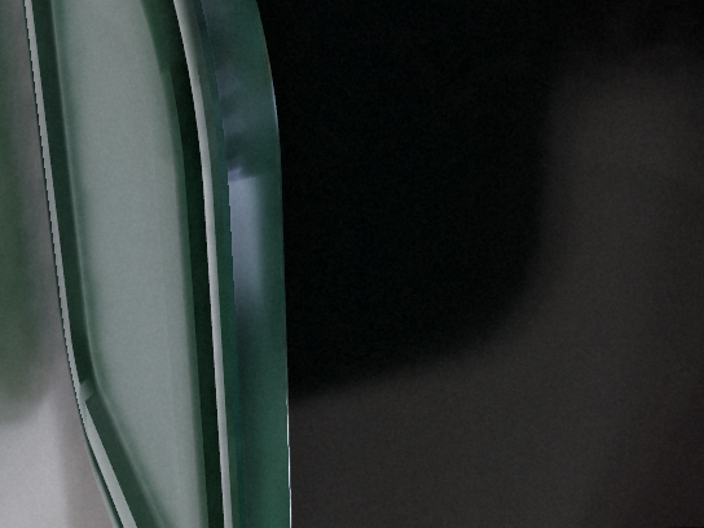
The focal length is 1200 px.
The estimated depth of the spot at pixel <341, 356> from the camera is 152mm.
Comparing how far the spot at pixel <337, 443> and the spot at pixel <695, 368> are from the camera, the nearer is the spot at pixel <695, 368>.
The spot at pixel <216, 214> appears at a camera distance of 82mm.
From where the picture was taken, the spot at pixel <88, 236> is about 146mm away.
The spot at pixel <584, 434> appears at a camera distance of 144mm.
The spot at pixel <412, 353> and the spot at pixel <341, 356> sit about 10mm from each other.
